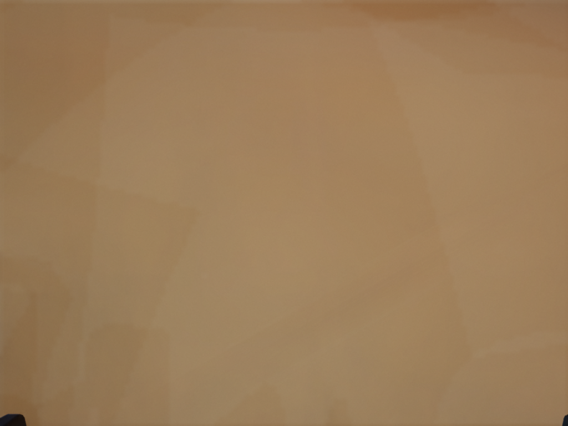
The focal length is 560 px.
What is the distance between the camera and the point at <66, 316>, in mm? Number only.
240

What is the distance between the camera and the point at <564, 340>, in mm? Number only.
266

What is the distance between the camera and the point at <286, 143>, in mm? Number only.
314

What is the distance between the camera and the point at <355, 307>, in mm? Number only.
261

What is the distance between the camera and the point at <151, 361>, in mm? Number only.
233

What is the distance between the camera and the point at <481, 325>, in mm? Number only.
264

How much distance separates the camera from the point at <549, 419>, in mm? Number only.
242

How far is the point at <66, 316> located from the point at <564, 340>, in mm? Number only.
230

